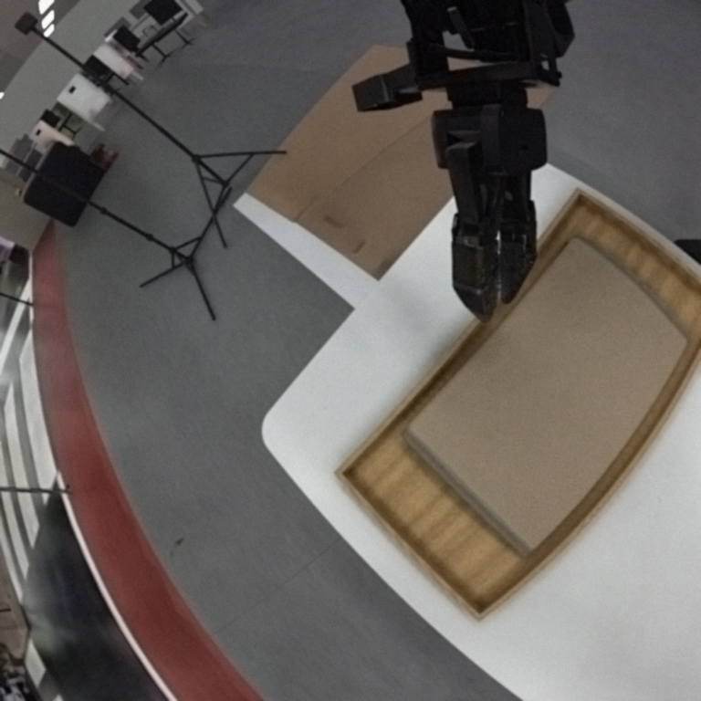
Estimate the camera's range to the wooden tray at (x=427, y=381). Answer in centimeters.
40.1
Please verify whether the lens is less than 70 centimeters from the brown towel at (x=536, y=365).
yes
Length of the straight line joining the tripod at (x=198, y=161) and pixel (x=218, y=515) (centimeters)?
174.8
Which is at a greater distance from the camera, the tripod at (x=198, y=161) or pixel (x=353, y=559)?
tripod at (x=198, y=161)
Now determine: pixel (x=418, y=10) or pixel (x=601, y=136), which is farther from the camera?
pixel (x=601, y=136)
